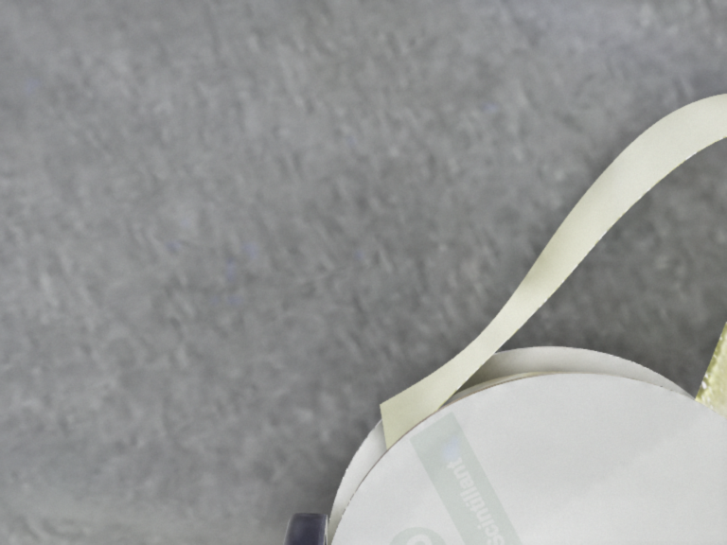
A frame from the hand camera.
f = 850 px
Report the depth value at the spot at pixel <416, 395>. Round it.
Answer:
0.15 m
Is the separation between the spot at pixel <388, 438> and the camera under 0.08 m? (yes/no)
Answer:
no
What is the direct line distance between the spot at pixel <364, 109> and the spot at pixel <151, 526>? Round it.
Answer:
0.11 m
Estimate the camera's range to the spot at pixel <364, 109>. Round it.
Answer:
0.19 m
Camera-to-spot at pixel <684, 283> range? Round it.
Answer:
0.19 m
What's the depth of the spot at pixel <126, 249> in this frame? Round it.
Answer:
0.19 m
